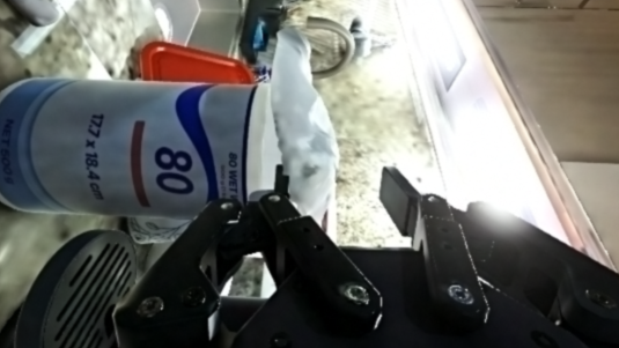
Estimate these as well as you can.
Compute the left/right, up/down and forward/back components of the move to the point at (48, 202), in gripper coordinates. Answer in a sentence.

Shift 19.0 cm to the left, 2.9 cm down and 2.8 cm forward.

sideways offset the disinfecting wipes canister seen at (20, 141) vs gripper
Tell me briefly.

Looks like 19.5 cm to the left.

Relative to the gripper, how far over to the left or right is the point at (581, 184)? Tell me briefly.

Best guess: 38.0 cm to the right.

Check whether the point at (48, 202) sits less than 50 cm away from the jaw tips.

yes

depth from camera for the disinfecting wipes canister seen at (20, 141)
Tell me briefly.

Looks like 18.5 cm.

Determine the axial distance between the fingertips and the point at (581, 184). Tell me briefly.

Around 19.5 cm forward.

